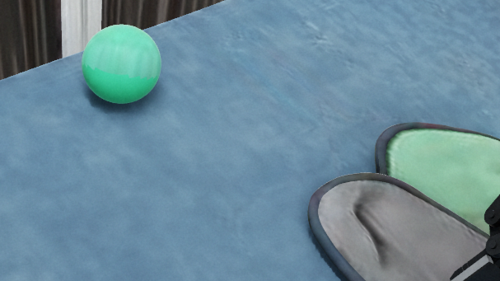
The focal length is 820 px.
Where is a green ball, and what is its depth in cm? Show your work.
Position in the image: (134, 58)
Edge pixels: (93, 36), (149, 92)
Span in pixels = √((149 − 93)² + (92 − 36)²) = 79 px
Actual span ≈ 6.2 cm
Depth = focal length × actual span / span in pixels = 820 × 6.2 / 79 = 64.4 cm
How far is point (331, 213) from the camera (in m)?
0.58
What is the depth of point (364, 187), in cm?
59.7
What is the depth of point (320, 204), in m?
0.59
